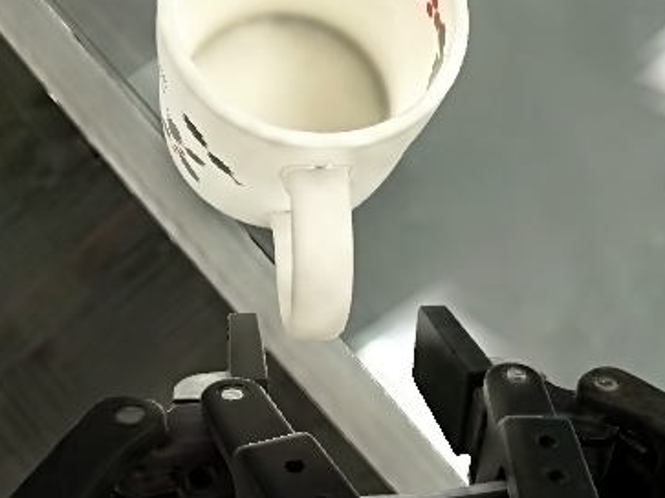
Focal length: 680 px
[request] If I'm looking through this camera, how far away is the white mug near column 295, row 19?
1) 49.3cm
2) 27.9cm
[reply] 2) 27.9cm
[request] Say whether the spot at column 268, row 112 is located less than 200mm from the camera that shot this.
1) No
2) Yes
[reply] 1) No
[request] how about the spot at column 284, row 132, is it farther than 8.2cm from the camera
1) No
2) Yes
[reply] 2) Yes
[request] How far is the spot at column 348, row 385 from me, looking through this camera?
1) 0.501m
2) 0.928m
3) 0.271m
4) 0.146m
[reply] 3) 0.271m
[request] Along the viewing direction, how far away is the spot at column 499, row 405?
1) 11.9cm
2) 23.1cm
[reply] 1) 11.9cm
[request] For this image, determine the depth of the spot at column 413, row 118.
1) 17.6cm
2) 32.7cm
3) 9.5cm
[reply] 1) 17.6cm
